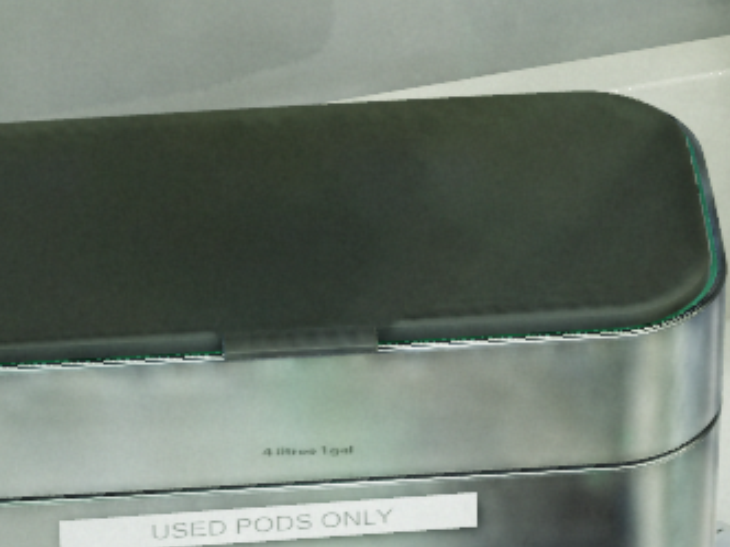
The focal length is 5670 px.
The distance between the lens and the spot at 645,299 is 1.60 meters.
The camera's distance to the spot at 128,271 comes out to 1.61 meters.
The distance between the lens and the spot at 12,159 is 1.66 meters.
